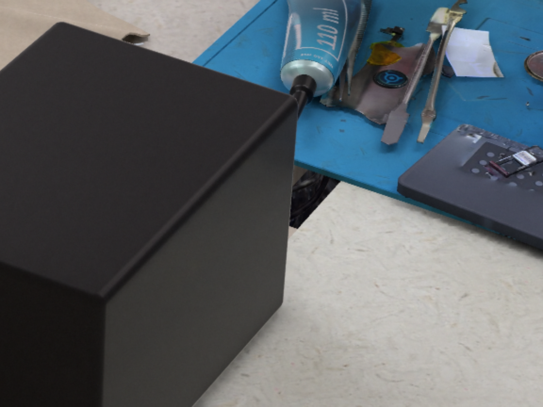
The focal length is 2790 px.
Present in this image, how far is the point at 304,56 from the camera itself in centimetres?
159.5

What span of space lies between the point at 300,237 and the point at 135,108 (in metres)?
0.179

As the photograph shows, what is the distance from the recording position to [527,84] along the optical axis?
163.2cm

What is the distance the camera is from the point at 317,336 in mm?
1424

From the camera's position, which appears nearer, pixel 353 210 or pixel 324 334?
pixel 324 334

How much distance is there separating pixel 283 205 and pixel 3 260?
0.198m

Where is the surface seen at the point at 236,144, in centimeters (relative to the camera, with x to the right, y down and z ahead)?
(-1.7, -2.8, 132.9)

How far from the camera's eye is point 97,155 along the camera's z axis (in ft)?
4.311

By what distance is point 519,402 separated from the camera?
139.0cm

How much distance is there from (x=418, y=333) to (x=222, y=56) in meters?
0.276

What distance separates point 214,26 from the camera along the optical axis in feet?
5.481

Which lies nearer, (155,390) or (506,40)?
(155,390)

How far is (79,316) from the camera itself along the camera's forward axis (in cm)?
123.0

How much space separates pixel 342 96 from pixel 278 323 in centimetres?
21.5

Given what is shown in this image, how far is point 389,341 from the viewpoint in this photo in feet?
4.674

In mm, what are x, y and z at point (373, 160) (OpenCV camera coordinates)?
(57, -24, 1556)

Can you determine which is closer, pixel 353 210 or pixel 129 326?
pixel 129 326
